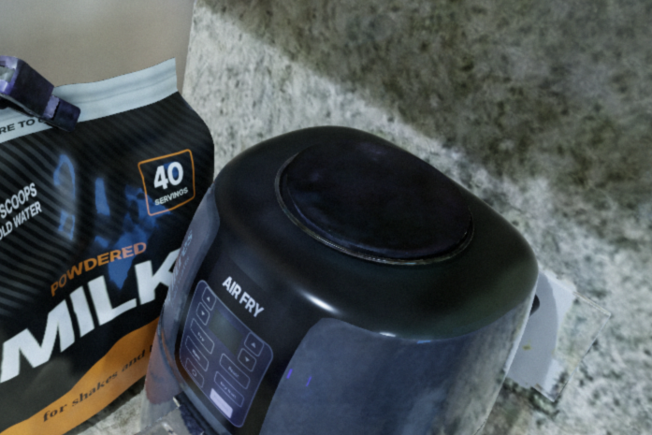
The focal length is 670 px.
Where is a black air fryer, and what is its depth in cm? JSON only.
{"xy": [369, 256], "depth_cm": 45.0}
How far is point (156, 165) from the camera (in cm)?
63.5
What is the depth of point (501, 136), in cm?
57.4
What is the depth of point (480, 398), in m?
0.49
